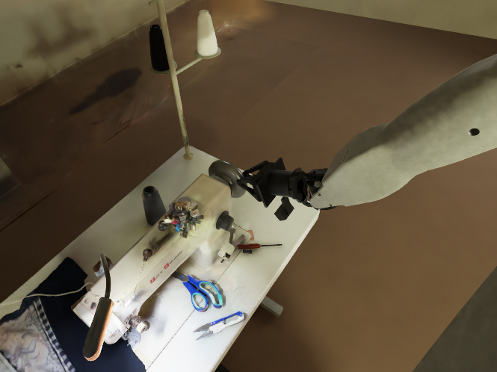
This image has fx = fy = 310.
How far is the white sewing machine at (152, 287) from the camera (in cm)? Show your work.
Physical size ≈ 42.2 cm
Endpoints: (108, 344), (230, 189)
Apparent size = √((230 - 108)² + (344 - 189)²) = 197 px
Distance from the camera = focal length · physical size / apparent size = 310 · 42.2 / 197 = 66.4 cm
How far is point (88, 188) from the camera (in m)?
2.193
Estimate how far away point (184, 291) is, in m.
0.821
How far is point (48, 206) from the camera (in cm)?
211.4
